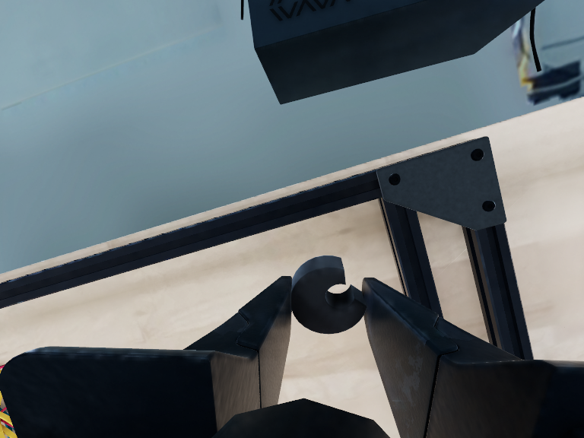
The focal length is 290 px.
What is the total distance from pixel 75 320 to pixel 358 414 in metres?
0.261

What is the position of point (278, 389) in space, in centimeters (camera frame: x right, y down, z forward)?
(-0.4, 4.9, 8.2)

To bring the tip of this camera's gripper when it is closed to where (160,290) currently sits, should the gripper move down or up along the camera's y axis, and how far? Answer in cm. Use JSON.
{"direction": "down", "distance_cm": 3.3}

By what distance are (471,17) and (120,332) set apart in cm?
90.5

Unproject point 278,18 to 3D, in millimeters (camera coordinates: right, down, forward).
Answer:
(-26, -393, 565)

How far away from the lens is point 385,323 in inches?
3.27

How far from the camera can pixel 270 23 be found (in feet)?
1.870

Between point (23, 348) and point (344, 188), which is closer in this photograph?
point (344, 188)

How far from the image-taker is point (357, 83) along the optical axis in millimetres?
983

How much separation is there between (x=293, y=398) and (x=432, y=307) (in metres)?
0.142

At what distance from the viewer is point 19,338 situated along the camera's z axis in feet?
0.860

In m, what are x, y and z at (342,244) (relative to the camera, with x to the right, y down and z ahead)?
(0.040, 0.020, 0.228)

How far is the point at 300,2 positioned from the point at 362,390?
649mm

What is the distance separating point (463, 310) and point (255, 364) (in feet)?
0.746

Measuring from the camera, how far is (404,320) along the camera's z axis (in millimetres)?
72

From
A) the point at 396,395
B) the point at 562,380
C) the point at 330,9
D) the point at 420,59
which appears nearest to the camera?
the point at 562,380

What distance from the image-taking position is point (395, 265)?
0.739 feet

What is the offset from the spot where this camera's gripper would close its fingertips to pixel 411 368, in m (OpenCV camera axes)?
(0.015, 0.007, -0.042)

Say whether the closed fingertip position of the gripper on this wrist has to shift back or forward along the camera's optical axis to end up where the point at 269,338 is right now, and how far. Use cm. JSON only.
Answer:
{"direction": "back", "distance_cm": 4.3}

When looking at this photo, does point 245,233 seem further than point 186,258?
No

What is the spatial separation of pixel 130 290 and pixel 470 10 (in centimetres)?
83.2

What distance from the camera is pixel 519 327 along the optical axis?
0.206 meters

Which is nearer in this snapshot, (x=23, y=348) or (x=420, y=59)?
(x=23, y=348)

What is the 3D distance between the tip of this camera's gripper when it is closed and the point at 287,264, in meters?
0.124

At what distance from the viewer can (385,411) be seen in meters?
0.246

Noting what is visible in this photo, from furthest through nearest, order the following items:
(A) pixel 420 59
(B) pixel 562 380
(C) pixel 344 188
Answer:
(A) pixel 420 59 > (C) pixel 344 188 > (B) pixel 562 380

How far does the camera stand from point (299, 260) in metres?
0.232
